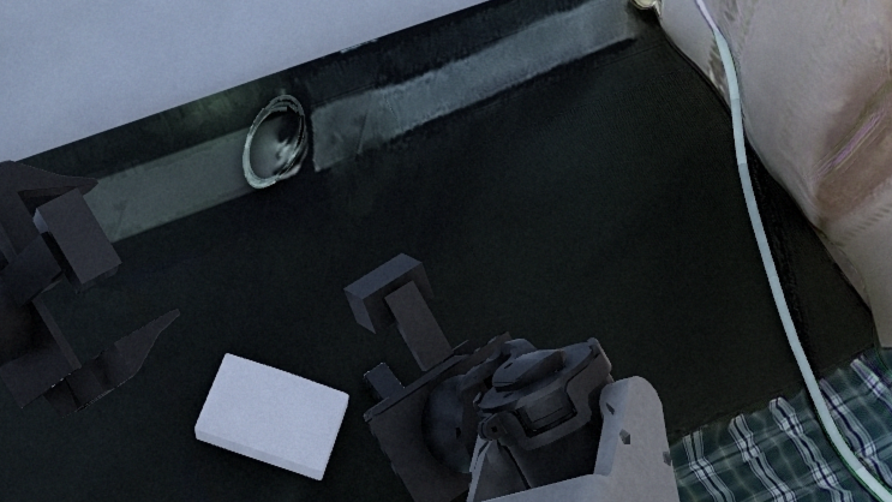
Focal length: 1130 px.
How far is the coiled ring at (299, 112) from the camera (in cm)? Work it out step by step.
Actual size ~ 4.2 cm
Edges: (249, 130), (297, 153)
Size in the image = sqrt((297 - 249)**2 + (153 - 130)**2) = 53 px
Depth = focal length * actual size / size in the image = 1130 * 4.2 / 53 = 89.5 cm
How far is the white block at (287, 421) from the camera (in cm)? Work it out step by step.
Actual size ~ 9.1 cm
Edges: (208, 394), (336, 438)
Size in the image = sqrt((336 - 208)**2 + (438 - 394)**2) = 135 px
Depth = focal length * actual size / size in the image = 1130 * 9.1 / 135 = 76.2 cm
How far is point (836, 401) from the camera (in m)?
0.805
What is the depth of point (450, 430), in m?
0.609
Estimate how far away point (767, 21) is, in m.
0.771
